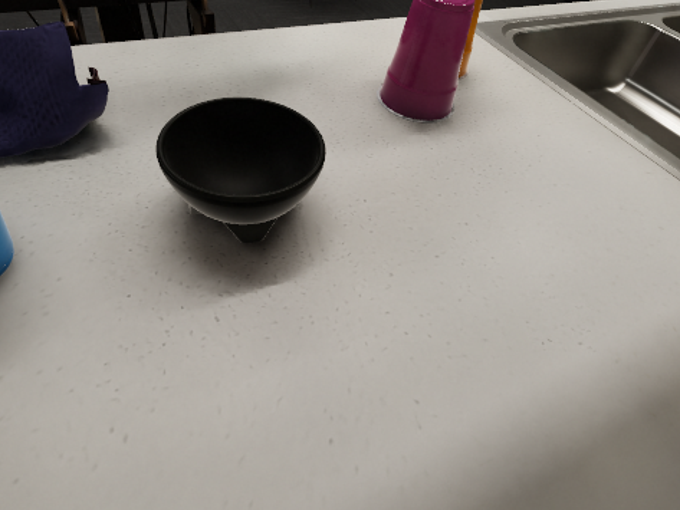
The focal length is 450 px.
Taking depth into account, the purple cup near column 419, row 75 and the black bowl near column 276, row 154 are 7.3 inches apart.
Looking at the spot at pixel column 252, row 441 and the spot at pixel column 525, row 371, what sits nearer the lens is the spot at pixel column 252, row 441.
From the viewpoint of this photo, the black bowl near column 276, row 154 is 15.0 inches away.
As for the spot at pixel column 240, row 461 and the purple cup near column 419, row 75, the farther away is the purple cup near column 419, row 75.
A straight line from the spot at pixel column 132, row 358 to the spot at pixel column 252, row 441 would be 3.6 inches long.
